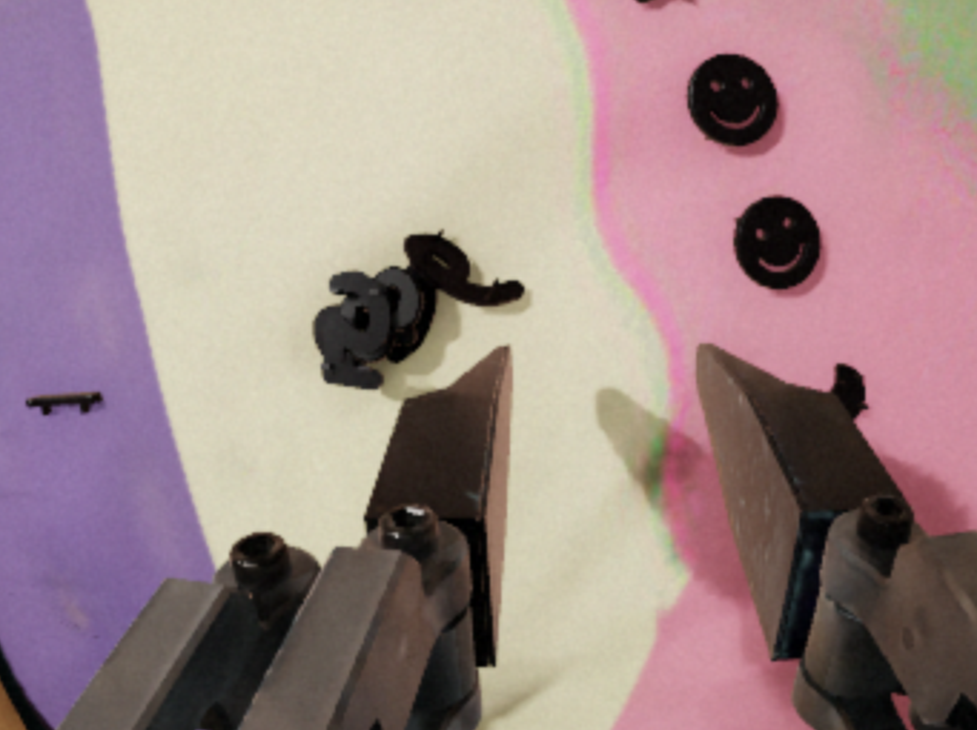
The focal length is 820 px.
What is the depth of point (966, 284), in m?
0.16
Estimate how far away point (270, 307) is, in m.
0.16
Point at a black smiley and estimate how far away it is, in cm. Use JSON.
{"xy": [757, 90], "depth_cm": 14.6}
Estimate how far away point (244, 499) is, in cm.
16.7
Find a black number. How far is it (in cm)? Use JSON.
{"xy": [454, 279], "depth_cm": 14.7}
